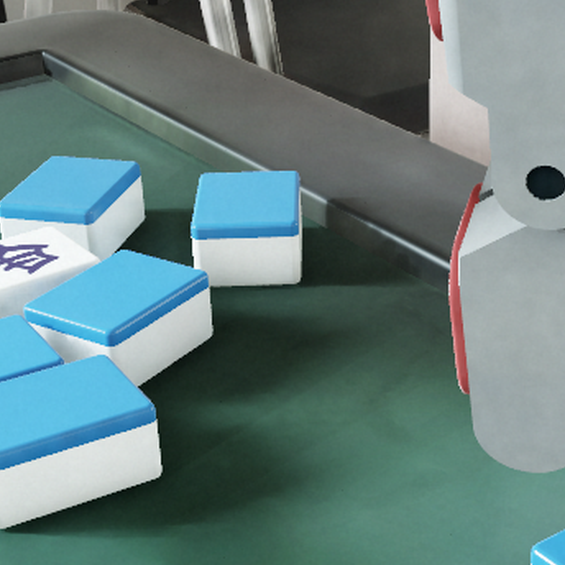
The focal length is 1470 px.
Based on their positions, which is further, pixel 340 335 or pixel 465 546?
pixel 340 335

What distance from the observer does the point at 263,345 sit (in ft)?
1.449

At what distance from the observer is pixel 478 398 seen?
0.789 feet

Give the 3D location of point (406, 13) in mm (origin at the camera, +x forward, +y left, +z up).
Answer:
(1751, -147, 315)

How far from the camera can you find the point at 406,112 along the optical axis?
5.047 feet

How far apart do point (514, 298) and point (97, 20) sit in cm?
53.4

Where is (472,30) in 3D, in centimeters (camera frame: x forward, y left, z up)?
(20.1, -2.6, 3.4)

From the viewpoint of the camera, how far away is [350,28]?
1.710 metres

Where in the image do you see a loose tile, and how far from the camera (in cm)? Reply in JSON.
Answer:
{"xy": [7, 353], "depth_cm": 39.8}

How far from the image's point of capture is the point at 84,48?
2.240 ft

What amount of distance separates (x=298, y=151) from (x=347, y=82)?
1.022 meters

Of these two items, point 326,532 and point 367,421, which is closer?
point 326,532

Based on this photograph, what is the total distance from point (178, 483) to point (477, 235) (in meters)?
0.171

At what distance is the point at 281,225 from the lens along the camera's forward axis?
46.8cm

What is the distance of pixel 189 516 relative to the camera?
1.192ft

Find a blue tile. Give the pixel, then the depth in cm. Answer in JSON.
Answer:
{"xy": [268, 248], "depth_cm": 47.2}

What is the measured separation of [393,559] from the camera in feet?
1.125

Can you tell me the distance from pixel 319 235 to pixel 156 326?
4.17 inches

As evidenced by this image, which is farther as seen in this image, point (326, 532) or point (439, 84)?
point (439, 84)
